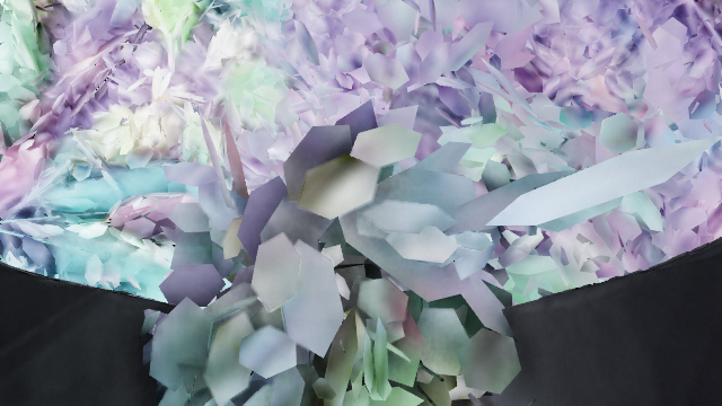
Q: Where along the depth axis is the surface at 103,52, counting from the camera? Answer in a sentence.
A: Its depth is about 17.5 centimeters.
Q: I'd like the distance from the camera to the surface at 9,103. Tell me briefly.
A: Somewhere near 17.3 centimeters.
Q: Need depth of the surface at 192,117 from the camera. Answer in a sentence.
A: It's 15.8 centimeters away.
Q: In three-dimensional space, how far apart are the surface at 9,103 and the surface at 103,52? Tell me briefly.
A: Around 5.1 centimeters, point to point.
